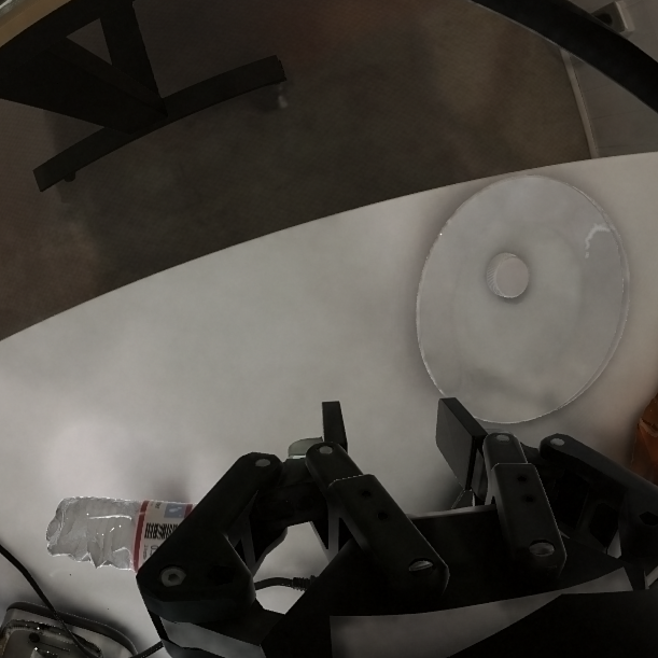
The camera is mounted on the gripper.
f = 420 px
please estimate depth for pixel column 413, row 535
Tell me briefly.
Pixel column 413, row 535 sits 7.5 centimeters from the camera.

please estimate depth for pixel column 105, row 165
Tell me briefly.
Pixel column 105, row 165 sits 88.3 centimeters from the camera.

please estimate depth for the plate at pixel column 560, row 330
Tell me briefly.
The plate at pixel column 560, row 330 sits 27.7 centimeters from the camera.

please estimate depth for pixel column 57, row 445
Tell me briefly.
Pixel column 57, row 445 sits 28.0 centimeters from the camera.

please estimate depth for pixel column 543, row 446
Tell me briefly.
Pixel column 543, row 446 sits 11.8 centimeters from the camera.

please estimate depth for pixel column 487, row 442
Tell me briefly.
Pixel column 487, row 442 sits 12.2 centimeters from the camera.

